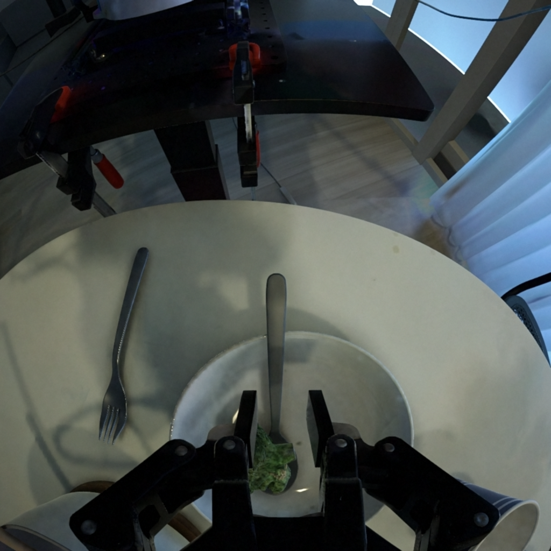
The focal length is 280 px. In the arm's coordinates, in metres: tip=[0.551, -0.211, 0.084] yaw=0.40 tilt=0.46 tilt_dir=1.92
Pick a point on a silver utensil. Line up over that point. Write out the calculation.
Silver utensil: at (276, 340)
Going straight down, the gripper lands at: (278, 391)
Offset right in the picture: about -0.001 m
Offset up in the picture: about 0.035 m
Picture right, in the arm's axes = (cos(yaw), sin(yaw)) = (cos(0.40), sin(0.40)) = (0.921, 0.389)
Picture up, in the arm's axes = (-sin(yaw), cos(yaw)) = (-0.389, 0.921)
Move = offset right * picture right + offset up * picture up = -0.001 * (0.921, 0.389) + 0.035 * (-0.389, 0.921) = (-0.015, 0.032) m
New position = tip + move = (0.551, -0.211) + (-0.015, 0.032) = (0.536, -0.179) m
Length of the move = sqrt((-0.015)^2 + 0.032^2) = 0.035 m
Lined up already (within 0.02 m)? 0.035 >= 0.02, so no
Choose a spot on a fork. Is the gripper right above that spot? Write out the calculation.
Fork: at (113, 394)
Going straight down, the gripper lands at: (278, 391)
Offset right in the picture: about -0.155 m
Offset up in the picture: about -0.022 m
Picture right, in the arm's axes = (cos(yaw), sin(yaw)) = (cos(0.40), sin(0.40)) = (0.921, 0.389)
Picture up, in the arm's axes = (-sin(yaw), cos(yaw)) = (-0.389, 0.921)
Move = offset right * picture right + offset up * picture up = -0.155 * (0.921, 0.389) + (-0.022) * (-0.389, 0.921) = (-0.134, -0.081) m
New position = tip + move = (0.551, -0.211) + (-0.134, -0.081) = (0.417, -0.292) m
Length of the move = sqrt((-0.134)^2 + (-0.081)^2) = 0.157 m
Lined up (within 0.02 m)? 0.157 >= 0.02, so no
